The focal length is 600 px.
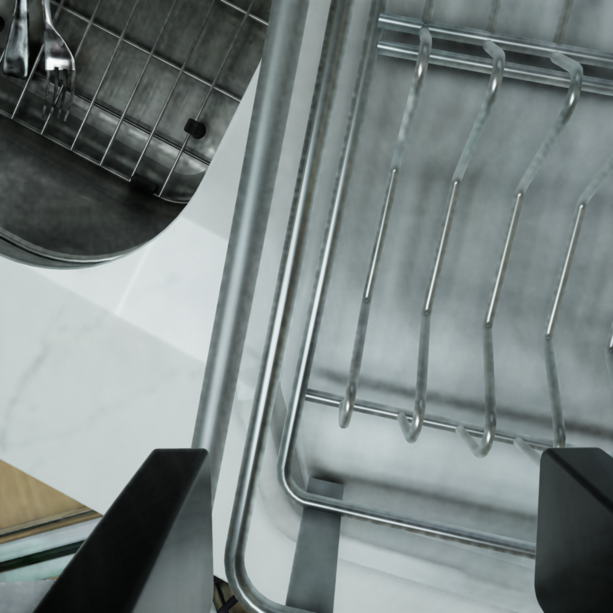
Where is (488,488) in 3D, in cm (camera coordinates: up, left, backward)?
(-8.0, -8.0, -26.3)

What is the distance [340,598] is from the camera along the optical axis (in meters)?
0.278

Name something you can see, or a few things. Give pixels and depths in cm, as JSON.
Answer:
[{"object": "sink grid", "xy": [139, 183], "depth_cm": 47.6}, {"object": "metal dish rack", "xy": [329, 510], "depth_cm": 24.3}, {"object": "steel fork", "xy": [55, 42], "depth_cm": 46.1}]

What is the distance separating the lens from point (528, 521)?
0.263m

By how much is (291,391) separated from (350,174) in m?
0.089

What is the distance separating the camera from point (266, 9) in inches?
18.41

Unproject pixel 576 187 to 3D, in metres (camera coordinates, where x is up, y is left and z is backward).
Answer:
(0.049, -0.110, -0.244)

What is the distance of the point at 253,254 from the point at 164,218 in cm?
35.4

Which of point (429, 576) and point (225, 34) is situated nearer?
point (429, 576)

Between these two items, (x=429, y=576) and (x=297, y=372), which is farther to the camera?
(x=429, y=576)

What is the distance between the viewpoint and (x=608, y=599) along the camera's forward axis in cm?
6.0

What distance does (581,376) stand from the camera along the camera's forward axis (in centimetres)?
25.3

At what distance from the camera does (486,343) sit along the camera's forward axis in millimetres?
221

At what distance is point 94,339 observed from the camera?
0.889 feet

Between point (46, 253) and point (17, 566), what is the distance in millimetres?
317

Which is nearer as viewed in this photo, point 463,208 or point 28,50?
point 463,208

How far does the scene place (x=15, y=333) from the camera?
27.4 cm

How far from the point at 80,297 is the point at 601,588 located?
9.78 inches
